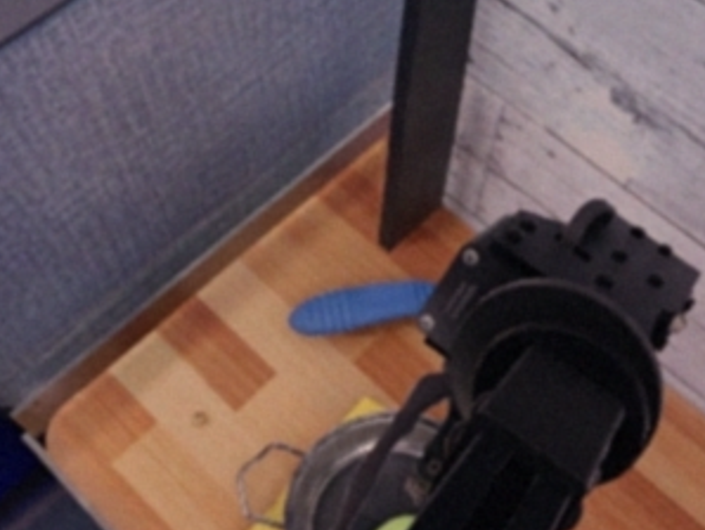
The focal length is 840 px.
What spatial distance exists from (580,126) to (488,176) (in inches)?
3.42

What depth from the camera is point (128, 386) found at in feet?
1.458

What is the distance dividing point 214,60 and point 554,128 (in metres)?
0.168

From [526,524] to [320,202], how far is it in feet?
1.199

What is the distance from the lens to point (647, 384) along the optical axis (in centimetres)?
18.1

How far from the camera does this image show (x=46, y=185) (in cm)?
38.0

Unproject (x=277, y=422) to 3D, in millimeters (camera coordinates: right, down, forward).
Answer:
(-37, 80, 435)

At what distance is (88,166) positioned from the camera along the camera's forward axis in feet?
1.291

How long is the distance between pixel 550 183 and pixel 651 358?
22.6 cm

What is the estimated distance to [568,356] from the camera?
7.22 inches

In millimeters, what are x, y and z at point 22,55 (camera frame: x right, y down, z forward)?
(-125, -80, 329)

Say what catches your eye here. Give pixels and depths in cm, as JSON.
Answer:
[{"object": "spoon", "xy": [322, 320], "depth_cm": 44.6}]

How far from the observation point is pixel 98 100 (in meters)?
0.373

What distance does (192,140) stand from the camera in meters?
0.440

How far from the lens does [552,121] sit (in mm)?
362
